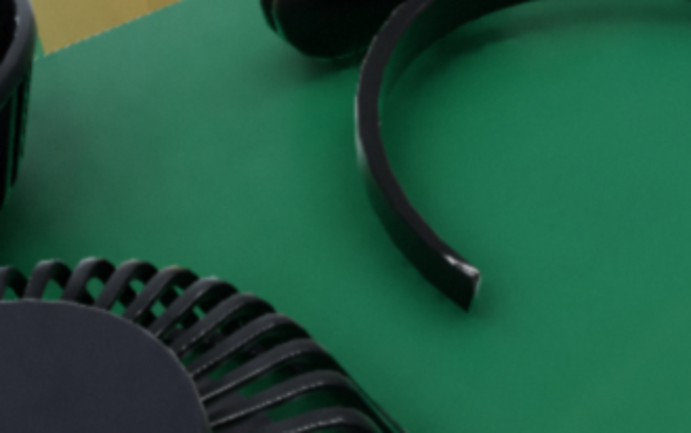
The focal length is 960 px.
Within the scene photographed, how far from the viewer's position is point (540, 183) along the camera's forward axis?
249 mm

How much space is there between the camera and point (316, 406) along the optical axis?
0.202 metres

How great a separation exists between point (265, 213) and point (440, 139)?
54 mm

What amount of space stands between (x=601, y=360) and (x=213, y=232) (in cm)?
10.4

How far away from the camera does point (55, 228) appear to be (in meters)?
0.258

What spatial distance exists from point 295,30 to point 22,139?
0.277 feet

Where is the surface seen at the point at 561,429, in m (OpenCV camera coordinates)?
(0.043, 0.043, 0.189)

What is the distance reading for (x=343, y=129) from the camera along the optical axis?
278mm

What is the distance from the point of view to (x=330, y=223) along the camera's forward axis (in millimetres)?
246

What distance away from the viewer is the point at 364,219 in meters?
0.246

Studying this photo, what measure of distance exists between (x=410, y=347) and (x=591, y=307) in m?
0.042

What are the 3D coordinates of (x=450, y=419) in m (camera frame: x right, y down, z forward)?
(0.022, 0.041, 0.195)

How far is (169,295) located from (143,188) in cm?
8.0

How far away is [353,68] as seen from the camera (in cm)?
30.4

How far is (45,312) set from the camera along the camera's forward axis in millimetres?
159

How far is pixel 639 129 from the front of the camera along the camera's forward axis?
0.862 ft

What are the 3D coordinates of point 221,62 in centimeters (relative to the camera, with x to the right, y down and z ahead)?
(-4.0, -5.1, 31.6)
